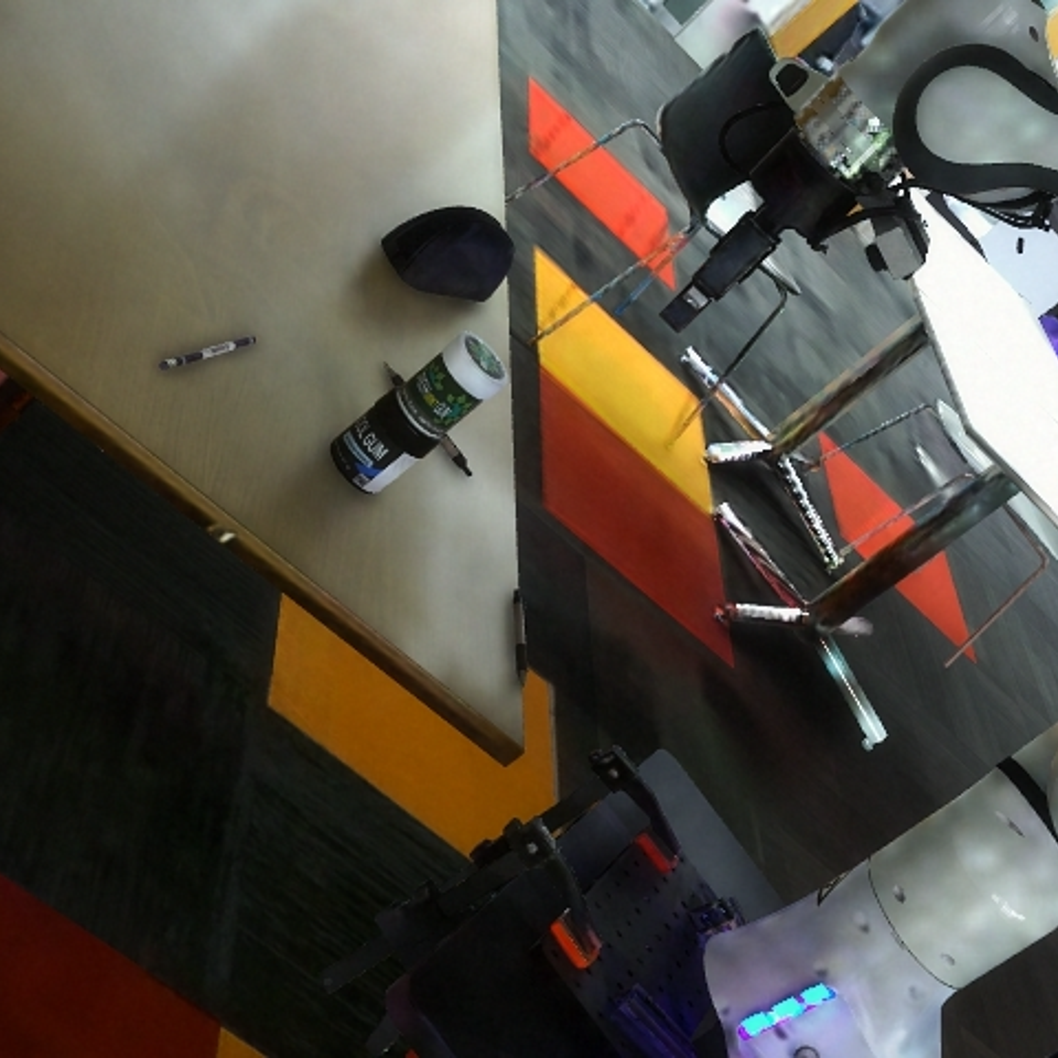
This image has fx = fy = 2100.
[INFO] the dark pouch_width: 10 centimeters
[INFO] the dark pouch distance to camera: 225 centimeters
[INFO] the round jar seen at [435, 404] z-depth: 181 centimeters
